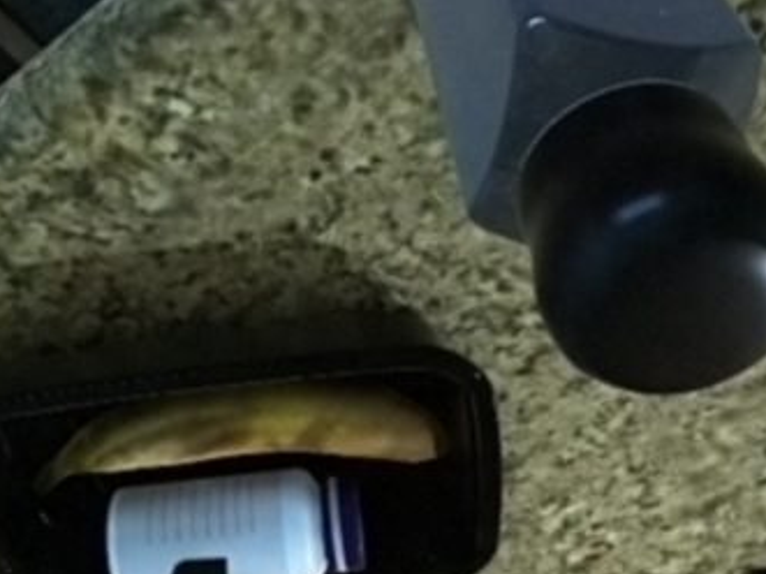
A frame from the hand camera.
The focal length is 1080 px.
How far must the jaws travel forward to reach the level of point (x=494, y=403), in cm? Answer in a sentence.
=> The fingertips would draw level with point (x=494, y=403) after a forward move of 22 cm.
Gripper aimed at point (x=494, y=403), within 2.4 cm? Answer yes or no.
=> no
